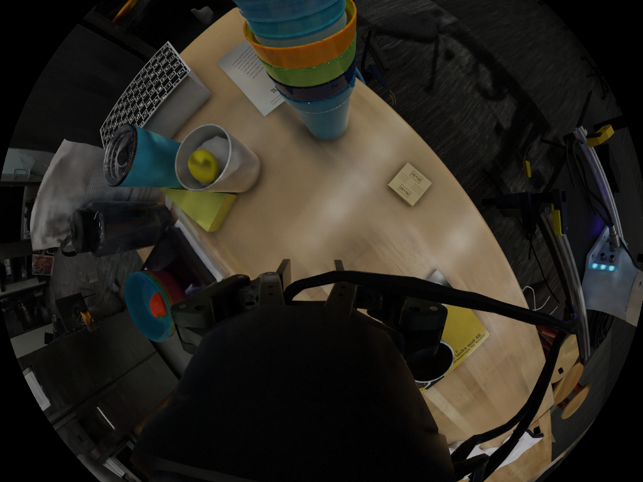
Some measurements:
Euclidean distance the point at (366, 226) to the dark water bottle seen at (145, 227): 0.38 metres.
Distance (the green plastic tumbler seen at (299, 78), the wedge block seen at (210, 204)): 0.26 metres.
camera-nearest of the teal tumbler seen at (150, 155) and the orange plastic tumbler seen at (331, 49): The orange plastic tumbler.
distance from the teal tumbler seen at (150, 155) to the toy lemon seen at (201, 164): 0.09 metres.
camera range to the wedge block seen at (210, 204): 0.34 metres.
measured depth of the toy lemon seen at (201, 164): 0.23 metres.
